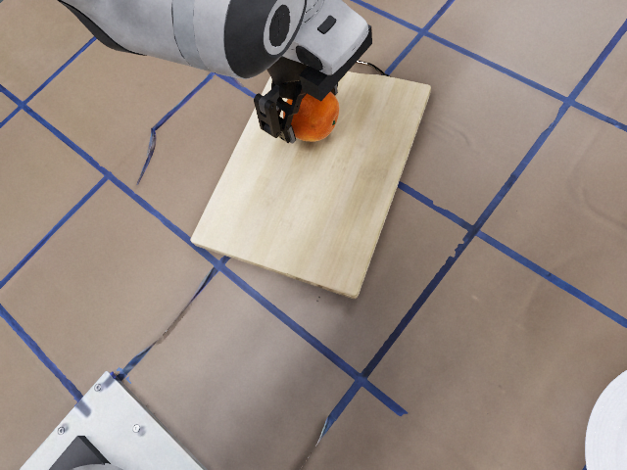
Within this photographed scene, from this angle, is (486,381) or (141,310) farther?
(141,310)

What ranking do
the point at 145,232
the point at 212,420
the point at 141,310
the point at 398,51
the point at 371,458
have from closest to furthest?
the point at 371,458, the point at 212,420, the point at 141,310, the point at 145,232, the point at 398,51

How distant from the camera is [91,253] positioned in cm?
69.0

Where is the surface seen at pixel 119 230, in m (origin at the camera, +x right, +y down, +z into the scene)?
(-0.282, -0.006, 0.698)

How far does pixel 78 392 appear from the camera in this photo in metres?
0.616

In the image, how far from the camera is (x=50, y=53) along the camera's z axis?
856 millimetres

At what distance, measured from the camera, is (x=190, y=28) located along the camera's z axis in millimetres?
367

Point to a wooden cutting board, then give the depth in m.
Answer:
(273, 218), 0.649 m

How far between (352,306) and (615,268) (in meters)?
0.319

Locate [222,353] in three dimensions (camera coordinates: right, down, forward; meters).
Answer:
(-0.114, 0.150, 0.608)

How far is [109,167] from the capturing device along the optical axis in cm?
74.3

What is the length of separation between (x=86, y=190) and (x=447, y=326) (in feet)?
1.829

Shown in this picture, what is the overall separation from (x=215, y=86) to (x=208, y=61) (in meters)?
0.407

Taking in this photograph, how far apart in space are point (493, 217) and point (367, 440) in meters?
0.317

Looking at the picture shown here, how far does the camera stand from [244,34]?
0.363 meters

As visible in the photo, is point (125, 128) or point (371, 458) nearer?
point (371, 458)

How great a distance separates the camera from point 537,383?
544 millimetres

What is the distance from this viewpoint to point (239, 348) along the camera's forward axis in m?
0.608
